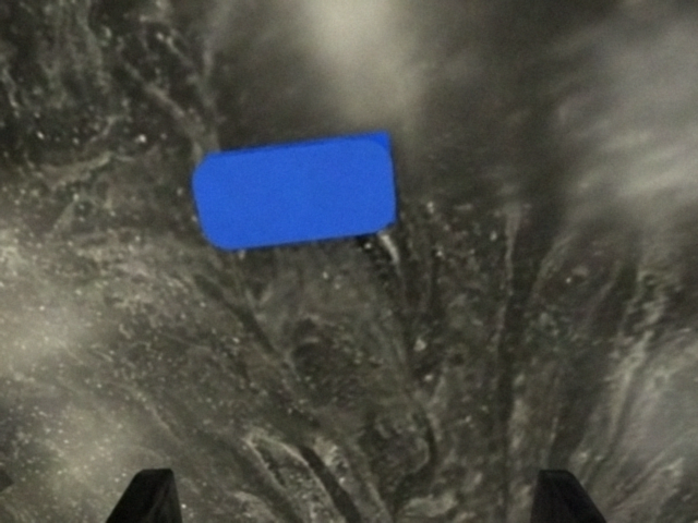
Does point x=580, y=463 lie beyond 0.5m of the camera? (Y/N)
N.
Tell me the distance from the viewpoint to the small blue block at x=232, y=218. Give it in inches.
4.4in.
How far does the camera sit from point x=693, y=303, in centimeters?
18.5cm.
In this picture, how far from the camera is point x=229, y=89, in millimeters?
156mm.
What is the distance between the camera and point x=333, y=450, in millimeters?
210mm.
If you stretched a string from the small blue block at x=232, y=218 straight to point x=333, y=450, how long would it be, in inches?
6.1in.
